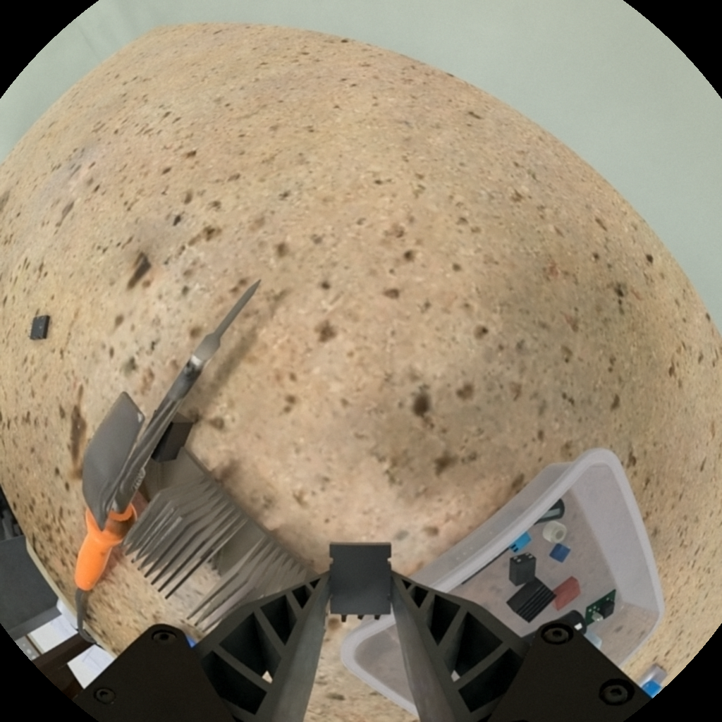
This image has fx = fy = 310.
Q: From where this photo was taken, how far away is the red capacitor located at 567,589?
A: About 0.124 m
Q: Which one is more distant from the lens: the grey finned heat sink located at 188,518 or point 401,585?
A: The grey finned heat sink located at 188,518
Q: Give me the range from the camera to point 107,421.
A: About 0.106 m
